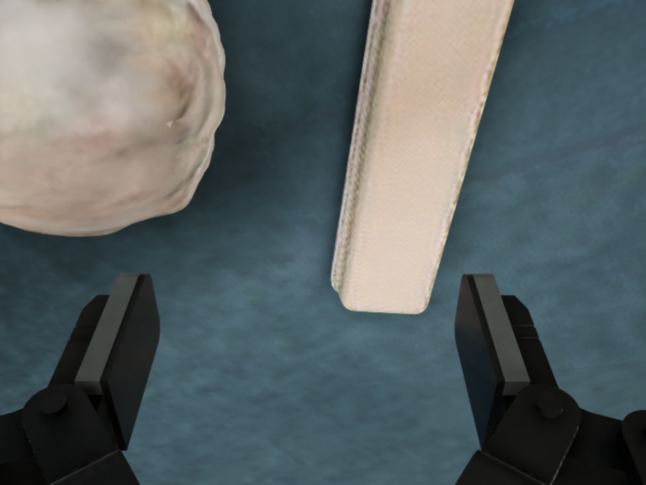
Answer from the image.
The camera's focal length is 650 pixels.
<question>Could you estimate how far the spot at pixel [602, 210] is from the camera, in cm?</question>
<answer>Depth: 31.7 cm.</answer>
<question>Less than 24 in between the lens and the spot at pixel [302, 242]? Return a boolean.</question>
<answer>True</answer>
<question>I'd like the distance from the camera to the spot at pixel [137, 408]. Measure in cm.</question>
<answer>Around 15.0 cm.</answer>
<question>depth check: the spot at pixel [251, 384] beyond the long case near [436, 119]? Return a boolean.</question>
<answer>True</answer>
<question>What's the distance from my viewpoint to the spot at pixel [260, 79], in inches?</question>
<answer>Around 10.6 in.</answer>
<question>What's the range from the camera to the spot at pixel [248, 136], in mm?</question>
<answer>Close to 285 mm.</answer>
